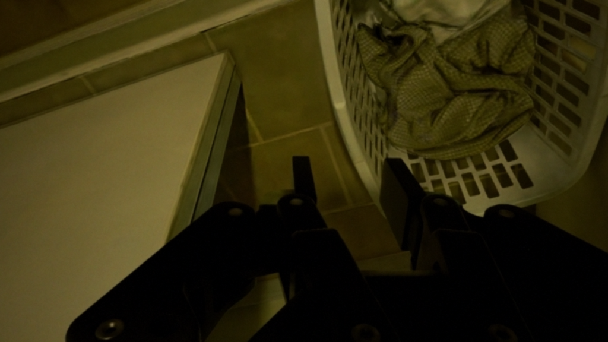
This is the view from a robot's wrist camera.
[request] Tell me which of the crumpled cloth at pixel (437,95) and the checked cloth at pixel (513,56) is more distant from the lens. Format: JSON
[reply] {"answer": "crumpled cloth"}
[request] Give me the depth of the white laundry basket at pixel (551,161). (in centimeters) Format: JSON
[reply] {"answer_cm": 80.4}
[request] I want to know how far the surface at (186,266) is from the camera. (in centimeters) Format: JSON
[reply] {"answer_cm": 9.3}
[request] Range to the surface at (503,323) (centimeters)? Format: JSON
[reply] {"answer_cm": 7.6}
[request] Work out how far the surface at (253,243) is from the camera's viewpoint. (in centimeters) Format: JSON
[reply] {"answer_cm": 11.7}
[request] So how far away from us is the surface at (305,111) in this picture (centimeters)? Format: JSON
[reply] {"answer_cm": 95.4}
